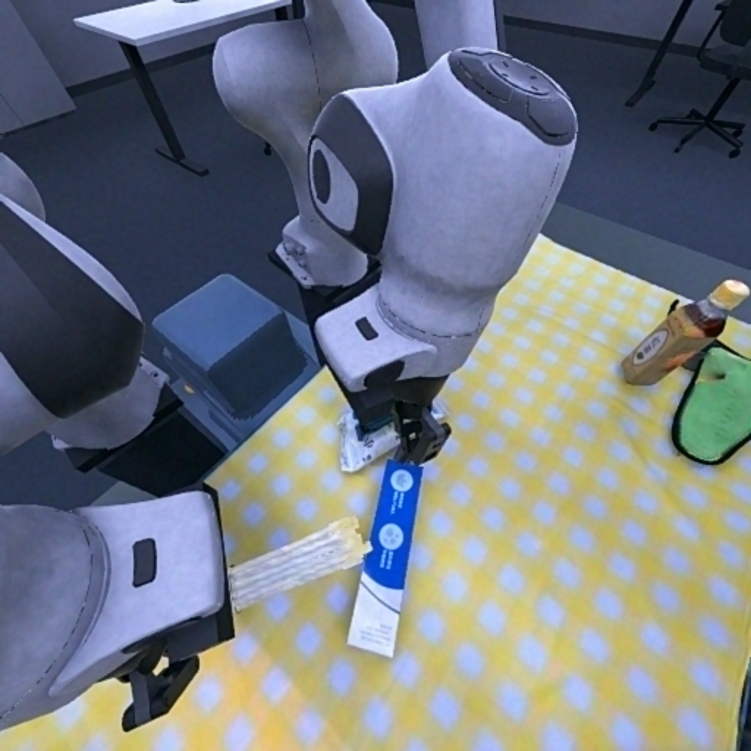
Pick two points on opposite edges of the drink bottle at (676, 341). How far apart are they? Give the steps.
Real size ~ 6.8 cm
Endpoints: (661, 321), (689, 357)
Size in pixels = sqrt((689 - 661)**2 + (357 - 321)**2) = 46 px
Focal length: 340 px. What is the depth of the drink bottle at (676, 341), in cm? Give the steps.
Distance = focal length * real size / size in pixels = 340 * 6.8 / 46 = 50.3 cm
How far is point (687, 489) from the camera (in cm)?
50.0
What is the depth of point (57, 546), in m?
0.15
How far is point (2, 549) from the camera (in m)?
0.12
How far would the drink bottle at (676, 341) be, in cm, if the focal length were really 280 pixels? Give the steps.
Distance = focal length * real size / size in pixels = 280 * 6.8 / 46 = 41.4 cm
